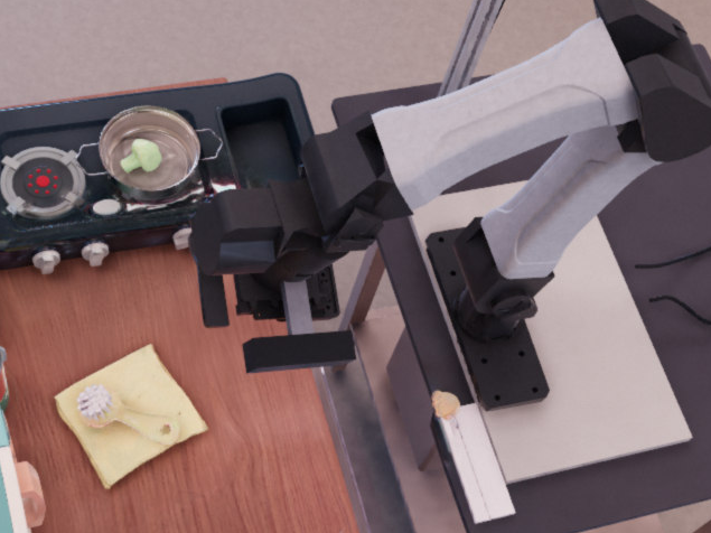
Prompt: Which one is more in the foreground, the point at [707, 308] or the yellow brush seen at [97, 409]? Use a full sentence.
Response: Between the point at [707, 308] and the yellow brush seen at [97, 409], the lens is nearest to the yellow brush seen at [97, 409].

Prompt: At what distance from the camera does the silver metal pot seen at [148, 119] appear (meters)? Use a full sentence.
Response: The depth at the silver metal pot seen at [148, 119] is 1.251 meters.

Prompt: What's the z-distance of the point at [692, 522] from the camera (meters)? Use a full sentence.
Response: In camera coordinates, the point at [692, 522] has a depth of 1.998 meters.

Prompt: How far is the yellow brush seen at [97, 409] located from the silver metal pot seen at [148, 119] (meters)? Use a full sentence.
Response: A straight line from the yellow brush seen at [97, 409] to the silver metal pot seen at [148, 119] would be 0.306 meters long.

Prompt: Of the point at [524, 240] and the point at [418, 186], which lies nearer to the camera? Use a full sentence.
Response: The nearer to the camera, of the point at [524, 240] and the point at [418, 186], is the point at [418, 186].

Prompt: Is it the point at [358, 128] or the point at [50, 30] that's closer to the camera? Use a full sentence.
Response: Of the point at [358, 128] and the point at [50, 30], the shallower in depth is the point at [358, 128].

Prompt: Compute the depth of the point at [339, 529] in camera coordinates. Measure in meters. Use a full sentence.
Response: Relative to the camera, the point at [339, 529] sits at a depth of 1.148 meters.

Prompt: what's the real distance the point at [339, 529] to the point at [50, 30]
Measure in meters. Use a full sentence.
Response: From the point at [339, 529] to the point at [50, 30] it is 1.397 meters.

